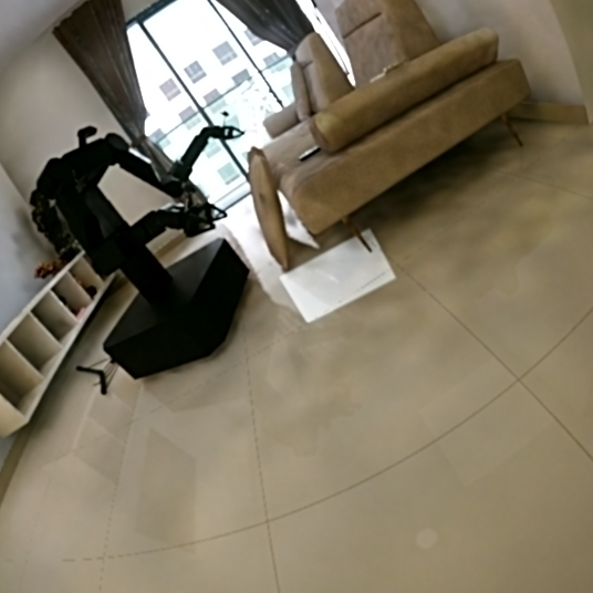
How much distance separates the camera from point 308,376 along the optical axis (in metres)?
0.935

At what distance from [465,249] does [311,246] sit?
2.500 ft

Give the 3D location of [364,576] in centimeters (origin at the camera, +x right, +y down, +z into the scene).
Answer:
(12.2, 49.9, 45.1)

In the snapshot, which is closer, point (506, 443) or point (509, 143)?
point (506, 443)

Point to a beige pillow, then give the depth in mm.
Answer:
[268, 211], 1367 mm

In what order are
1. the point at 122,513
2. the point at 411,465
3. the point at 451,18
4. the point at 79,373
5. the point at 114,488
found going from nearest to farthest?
the point at 411,465 < the point at 122,513 < the point at 114,488 < the point at 451,18 < the point at 79,373

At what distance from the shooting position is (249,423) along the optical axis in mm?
911

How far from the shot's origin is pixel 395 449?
0.629m

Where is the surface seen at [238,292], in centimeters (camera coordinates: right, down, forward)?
(-25.4, -1.5, 147.3)

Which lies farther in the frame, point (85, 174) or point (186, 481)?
point (85, 174)

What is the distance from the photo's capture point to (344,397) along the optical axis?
0.809 metres

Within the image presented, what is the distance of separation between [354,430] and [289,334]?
1.560ft

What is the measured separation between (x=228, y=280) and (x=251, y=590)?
116.4 cm

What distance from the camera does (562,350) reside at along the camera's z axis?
54.3 cm

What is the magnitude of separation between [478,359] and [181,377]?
42.14 inches

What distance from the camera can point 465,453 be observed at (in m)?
0.537

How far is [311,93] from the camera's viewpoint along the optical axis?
7.508 feet

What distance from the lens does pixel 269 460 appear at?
773mm
